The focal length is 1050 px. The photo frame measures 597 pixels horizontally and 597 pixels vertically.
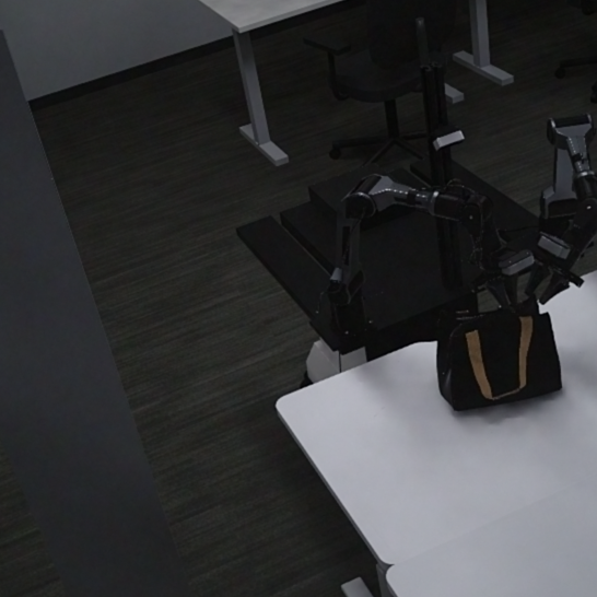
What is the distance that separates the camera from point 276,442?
3497mm

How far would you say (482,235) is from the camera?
2.23 meters

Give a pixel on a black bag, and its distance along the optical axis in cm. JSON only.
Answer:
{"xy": [508, 349], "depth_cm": 230.2}

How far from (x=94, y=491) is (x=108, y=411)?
0.29 metres

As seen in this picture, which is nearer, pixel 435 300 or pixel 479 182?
pixel 435 300

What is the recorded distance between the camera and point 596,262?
4.05m

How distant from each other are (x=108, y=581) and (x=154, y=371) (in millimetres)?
1388

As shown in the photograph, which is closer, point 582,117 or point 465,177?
point 582,117

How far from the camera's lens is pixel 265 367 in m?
3.85

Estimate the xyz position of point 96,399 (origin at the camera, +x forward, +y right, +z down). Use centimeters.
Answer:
(221.8, -42.8, 21.5)

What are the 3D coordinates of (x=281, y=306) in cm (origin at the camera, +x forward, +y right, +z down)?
(415.8, -6.7, 3.3)

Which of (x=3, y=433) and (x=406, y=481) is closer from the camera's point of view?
(x=406, y=481)

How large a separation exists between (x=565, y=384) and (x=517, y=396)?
0.406 ft

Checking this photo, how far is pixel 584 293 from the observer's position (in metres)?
2.64

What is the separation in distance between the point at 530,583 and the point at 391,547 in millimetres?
277

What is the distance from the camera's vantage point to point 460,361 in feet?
7.48

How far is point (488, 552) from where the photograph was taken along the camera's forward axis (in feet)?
6.59

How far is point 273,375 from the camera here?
379.8 centimetres
